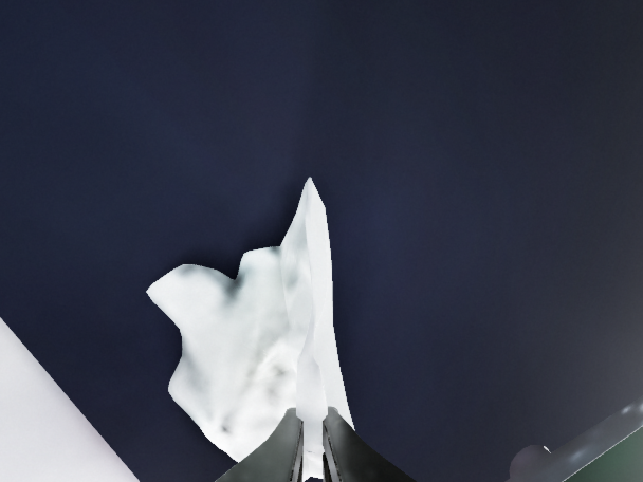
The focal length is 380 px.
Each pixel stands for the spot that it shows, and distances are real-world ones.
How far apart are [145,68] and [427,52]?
0.399ft

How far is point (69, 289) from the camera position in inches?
6.21

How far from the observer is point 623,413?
9.92 inches

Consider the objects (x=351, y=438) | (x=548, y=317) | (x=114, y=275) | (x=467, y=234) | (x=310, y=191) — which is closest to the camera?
(x=351, y=438)

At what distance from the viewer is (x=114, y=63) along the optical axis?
149 mm

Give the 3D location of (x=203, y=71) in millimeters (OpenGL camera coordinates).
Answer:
(-49, 69, -157)

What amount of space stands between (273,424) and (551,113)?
0.680ft

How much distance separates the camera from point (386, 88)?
175 mm

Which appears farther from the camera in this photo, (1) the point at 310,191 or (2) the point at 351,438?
(1) the point at 310,191

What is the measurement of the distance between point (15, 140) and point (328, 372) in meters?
0.15

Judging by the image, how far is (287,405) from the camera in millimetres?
181

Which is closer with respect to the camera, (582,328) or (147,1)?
(147,1)

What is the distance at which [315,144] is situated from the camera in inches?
6.76

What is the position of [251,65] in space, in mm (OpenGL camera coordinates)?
(-30, 73, -160)

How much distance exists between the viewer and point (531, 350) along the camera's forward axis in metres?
0.22

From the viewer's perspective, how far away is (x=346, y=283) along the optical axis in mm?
186

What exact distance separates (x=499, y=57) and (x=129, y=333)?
214 mm
